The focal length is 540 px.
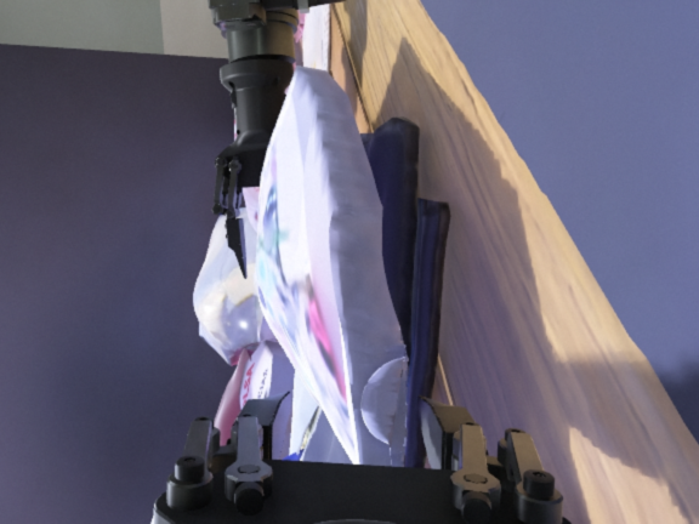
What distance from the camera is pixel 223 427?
0.794 meters

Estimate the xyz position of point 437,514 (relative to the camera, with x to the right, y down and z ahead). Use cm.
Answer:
(1.9, 5.6, 12.1)

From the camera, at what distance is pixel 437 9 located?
322 millimetres

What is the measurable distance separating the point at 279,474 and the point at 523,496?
0.058 metres

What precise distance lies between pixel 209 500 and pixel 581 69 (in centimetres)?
18.6

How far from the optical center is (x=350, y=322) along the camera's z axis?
0.780ft

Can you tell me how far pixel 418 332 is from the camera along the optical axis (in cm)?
34.7

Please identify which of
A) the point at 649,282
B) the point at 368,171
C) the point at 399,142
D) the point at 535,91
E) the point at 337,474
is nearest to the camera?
the point at 337,474

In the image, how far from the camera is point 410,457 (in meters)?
0.345

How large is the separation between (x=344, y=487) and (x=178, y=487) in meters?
0.039

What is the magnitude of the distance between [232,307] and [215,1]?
0.516 meters

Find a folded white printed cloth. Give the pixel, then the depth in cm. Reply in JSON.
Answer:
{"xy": [342, 280], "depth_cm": 24.4}

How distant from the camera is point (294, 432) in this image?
1.945 feet

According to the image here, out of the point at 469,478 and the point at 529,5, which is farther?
the point at 529,5

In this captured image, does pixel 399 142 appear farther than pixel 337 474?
Yes

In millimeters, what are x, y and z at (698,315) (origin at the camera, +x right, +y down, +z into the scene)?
(95, 15, 153)

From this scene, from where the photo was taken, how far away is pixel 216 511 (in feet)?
0.380

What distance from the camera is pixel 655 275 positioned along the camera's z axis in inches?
6.57
